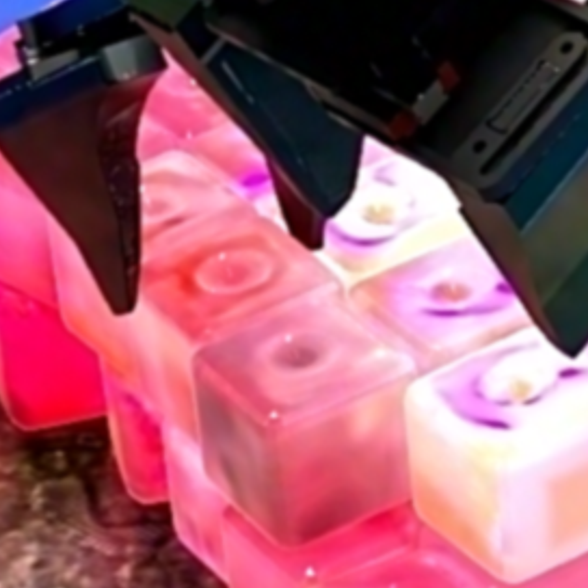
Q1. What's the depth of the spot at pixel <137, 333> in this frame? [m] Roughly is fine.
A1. 1.3 m.

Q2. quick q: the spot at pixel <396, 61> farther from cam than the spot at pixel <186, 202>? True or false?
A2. False.

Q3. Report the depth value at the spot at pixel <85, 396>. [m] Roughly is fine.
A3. 1.4 m.

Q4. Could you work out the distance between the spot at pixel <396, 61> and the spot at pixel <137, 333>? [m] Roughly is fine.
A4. 0.5 m.

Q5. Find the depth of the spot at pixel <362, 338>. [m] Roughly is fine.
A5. 1.3 m.

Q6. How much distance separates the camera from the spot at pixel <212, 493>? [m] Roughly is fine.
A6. 1.3 m.

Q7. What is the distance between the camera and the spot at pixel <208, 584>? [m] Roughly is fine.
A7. 1.3 m.

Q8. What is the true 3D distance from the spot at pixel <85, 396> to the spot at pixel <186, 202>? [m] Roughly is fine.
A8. 0.1 m.

